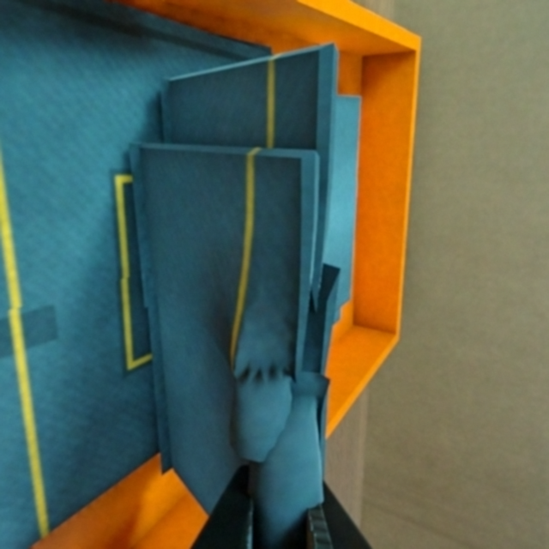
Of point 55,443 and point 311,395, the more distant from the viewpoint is point 55,443.
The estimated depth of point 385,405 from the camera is 43.1 cm.
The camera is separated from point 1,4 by 9.8 cm.
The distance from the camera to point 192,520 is 18.4 cm.
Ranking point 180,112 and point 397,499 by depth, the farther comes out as point 397,499.
